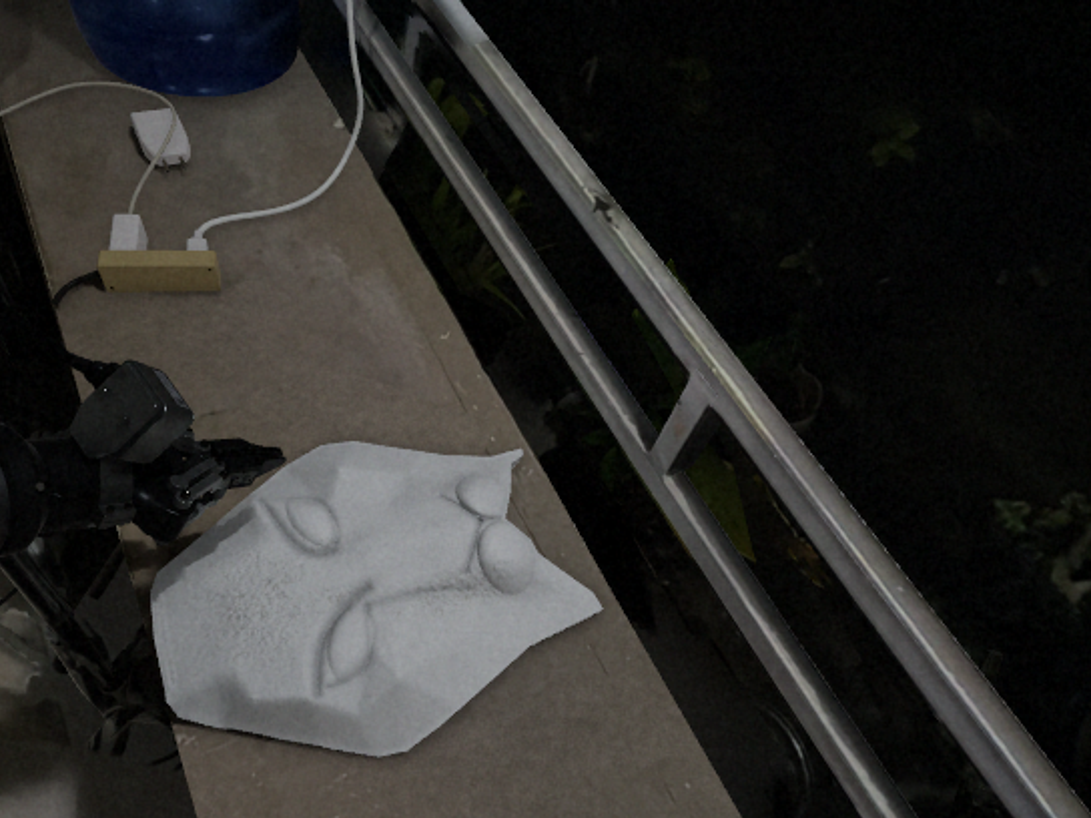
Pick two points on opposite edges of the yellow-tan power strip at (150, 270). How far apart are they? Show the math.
True span ≈ 13.8 cm
Endpoints: (78, 277), (218, 265)
Span in the image = sqrt((218 - 78)^2 + (277 - 265)^2) = 141 px
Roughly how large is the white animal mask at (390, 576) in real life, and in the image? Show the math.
True span ≈ 30.9 cm
Endpoints: (190, 721), (511, 489)
Span in the image = sqrt((511 - 190)^2 + (721 - 489)^2) = 396 px
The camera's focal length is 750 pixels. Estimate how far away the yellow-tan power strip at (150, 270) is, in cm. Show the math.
Depth = focal length * true span / span in the image = 750 * 13.8 / 141 = 73.4 cm
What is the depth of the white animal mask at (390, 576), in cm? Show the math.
Depth = focal length * true span / span in the image = 750 * 30.9 / 396 = 58.5 cm
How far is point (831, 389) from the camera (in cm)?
168.8
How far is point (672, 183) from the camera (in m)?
1.980
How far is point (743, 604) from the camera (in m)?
0.572
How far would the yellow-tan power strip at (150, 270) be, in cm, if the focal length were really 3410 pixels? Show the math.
Depth = focal length * true span / span in the image = 3410 * 13.8 / 141 = 333.7 cm
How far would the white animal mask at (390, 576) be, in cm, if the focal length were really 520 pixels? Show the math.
Depth = focal length * true span / span in the image = 520 * 30.9 / 396 = 40.6 cm
